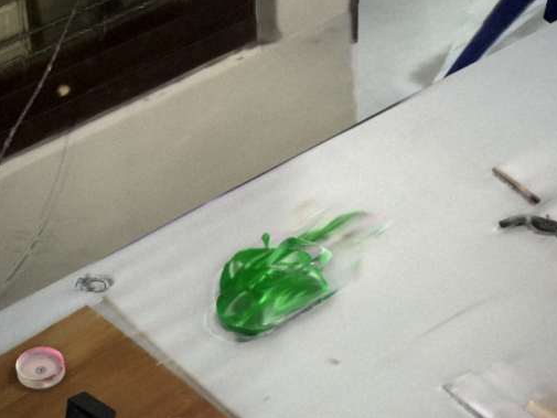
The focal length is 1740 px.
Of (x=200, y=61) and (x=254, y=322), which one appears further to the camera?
(x=200, y=61)

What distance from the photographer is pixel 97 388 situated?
6.198 feet

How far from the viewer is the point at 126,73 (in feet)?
8.953

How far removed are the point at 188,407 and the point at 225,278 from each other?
0.679 ft

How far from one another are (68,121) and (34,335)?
0.786 metres

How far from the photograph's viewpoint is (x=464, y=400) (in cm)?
186.5

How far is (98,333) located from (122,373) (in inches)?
2.80

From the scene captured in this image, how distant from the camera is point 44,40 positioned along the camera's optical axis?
264.8cm

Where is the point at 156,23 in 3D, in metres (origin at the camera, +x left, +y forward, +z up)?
(0.193, 2.745, 0.293)

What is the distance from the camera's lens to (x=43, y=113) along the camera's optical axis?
2647mm

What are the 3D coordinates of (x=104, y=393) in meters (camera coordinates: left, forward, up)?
(0.189, 1.884, -0.200)

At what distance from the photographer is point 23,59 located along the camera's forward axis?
2.614 m

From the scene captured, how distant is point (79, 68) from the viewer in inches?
104.85

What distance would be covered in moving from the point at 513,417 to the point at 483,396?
1.77 inches

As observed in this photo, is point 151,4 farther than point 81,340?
Yes

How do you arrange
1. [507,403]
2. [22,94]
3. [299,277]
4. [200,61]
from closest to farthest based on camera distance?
[507,403], [299,277], [22,94], [200,61]

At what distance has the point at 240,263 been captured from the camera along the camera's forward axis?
2.035 metres
